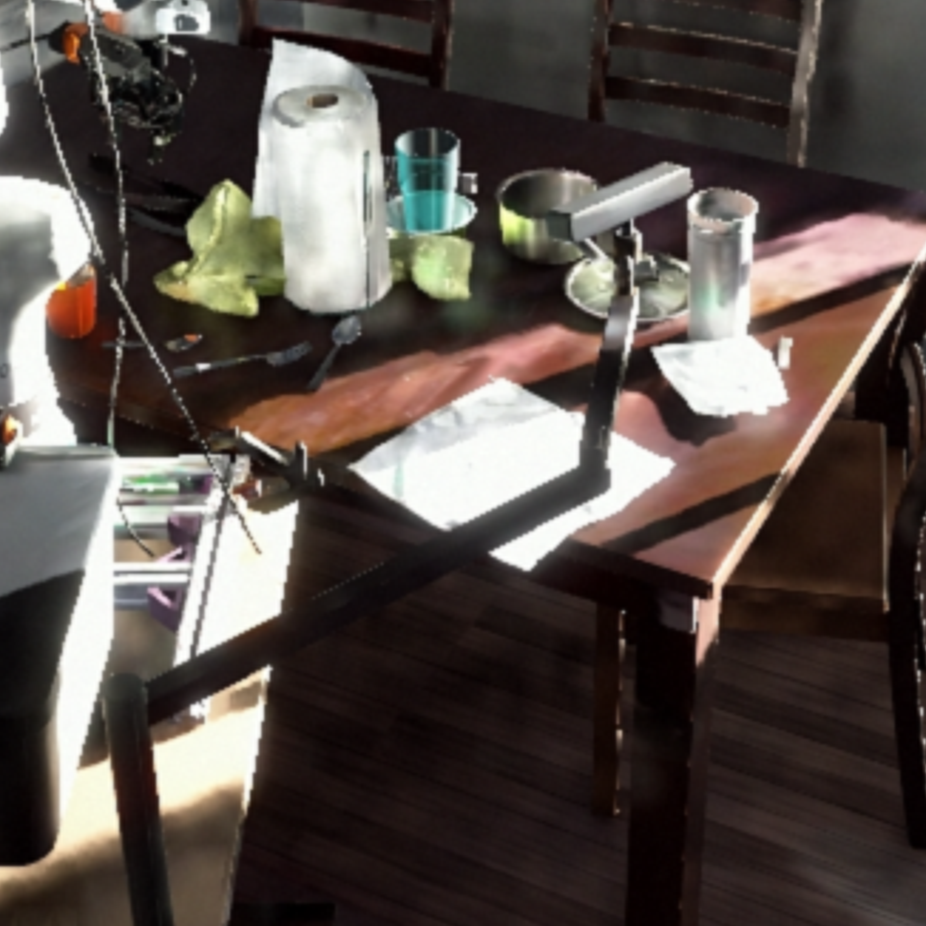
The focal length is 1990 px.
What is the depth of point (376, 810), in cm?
292.8
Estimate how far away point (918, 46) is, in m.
3.490
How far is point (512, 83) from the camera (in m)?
3.940
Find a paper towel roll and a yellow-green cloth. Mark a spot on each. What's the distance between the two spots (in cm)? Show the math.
Paper towel roll: pixel (299, 151), depth: about 255.7 cm
Yellow-green cloth: pixel (214, 268), depth: about 266.5 cm
Offset in the image plane: about 19.3 cm
Depth offset = 266.5 - 255.7 = 10.8 cm
Distance = sqrt(offset in the image plane^2 + depth offset^2) = sqrt(19.3^2 + 10.8^2) = 22.1 cm
